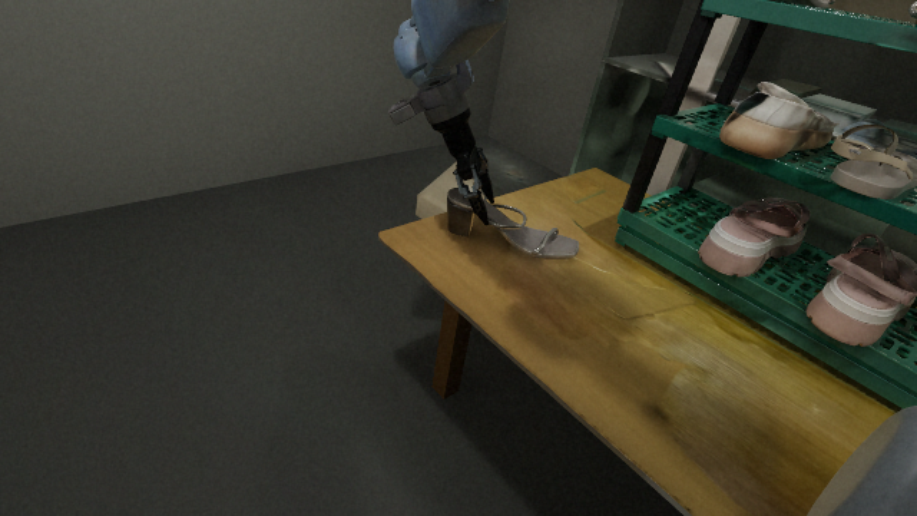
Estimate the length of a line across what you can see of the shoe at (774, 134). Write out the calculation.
Physical size ≈ 10.1 cm
Edges: (762, 157), (797, 96)
Apparent size = √((797 - 762)² + (157 - 96)²) = 70 px
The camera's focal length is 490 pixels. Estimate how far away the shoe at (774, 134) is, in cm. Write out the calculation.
Distance = focal length · physical size / apparent size = 490 · 10.1 / 70 = 70.7 cm
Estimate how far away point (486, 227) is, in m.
0.952
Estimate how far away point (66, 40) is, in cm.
125.6
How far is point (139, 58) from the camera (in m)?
1.374
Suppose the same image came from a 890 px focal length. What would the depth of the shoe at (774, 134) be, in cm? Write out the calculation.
Distance = focal length · physical size / apparent size = 890 · 10.1 / 70 = 128.4 cm
